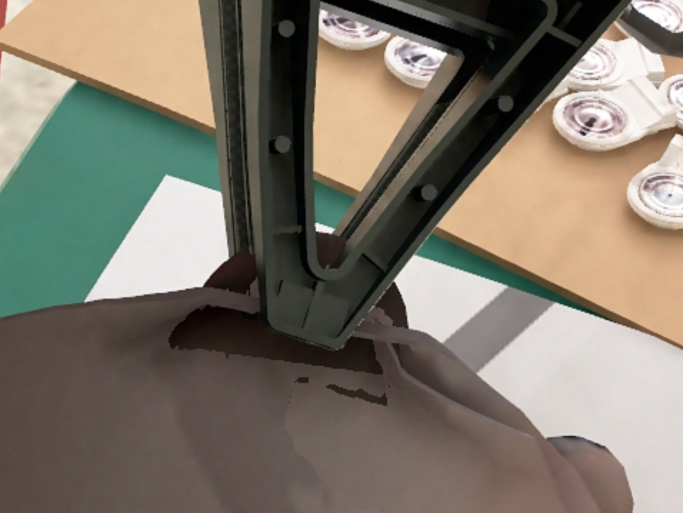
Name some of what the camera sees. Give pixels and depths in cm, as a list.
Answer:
- housing [616,120]: 65.6 cm

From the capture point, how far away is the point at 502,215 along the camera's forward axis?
2.074 ft

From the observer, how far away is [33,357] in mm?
407

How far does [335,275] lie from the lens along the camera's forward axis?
0.422m

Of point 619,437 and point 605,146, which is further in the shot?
point 605,146

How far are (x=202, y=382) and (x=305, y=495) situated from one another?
0.025m

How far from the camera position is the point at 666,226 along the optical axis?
630mm

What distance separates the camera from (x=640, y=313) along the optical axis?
0.611 meters

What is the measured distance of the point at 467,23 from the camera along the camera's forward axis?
42.7cm

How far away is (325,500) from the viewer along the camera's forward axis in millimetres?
431

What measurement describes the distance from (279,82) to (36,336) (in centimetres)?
5.8

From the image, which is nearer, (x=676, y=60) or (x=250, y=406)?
(x=250, y=406)

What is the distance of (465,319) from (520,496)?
17.3 cm

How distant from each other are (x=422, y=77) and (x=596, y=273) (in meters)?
0.075

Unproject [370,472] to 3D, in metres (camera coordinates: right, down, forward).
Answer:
(0.005, 0.036, 0.434)

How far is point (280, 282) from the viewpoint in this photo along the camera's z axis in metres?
0.422

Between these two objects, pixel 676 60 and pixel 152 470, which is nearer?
pixel 152 470

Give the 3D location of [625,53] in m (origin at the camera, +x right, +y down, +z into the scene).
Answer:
(0.073, -0.052, 0.677)
